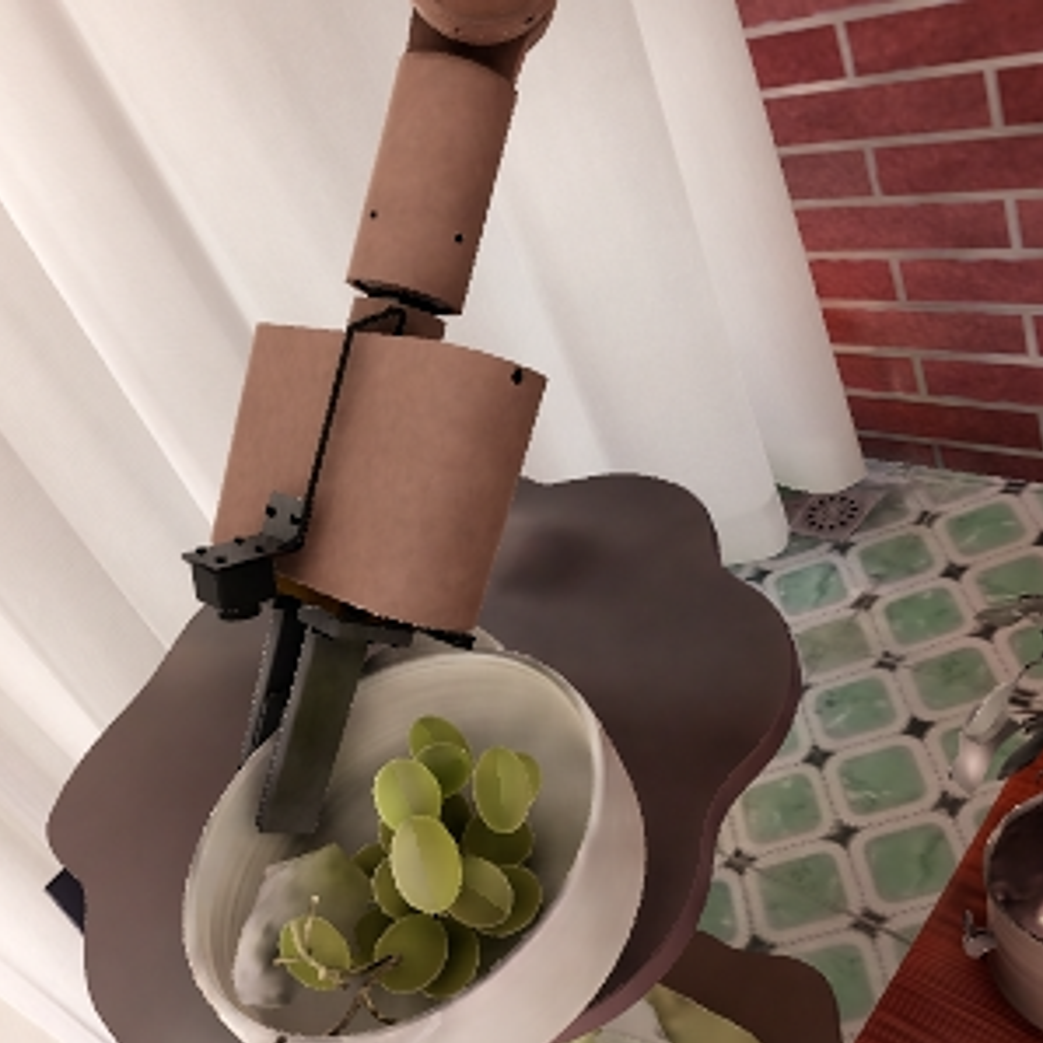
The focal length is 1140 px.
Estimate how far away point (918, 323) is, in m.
1.330
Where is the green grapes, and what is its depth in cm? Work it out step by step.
Position in the image: (432, 806)
Edge pixels: (289, 1004), (533, 759)
Apparent span = √((533 - 289)² + (1004 - 759)²) = 346 px
Real span ≈ 11.6 cm
Depth = focal length × real span / apparent span = 1140 × 11.6 / 346 = 38.2 cm
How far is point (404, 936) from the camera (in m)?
0.372
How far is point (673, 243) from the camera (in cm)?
107.5
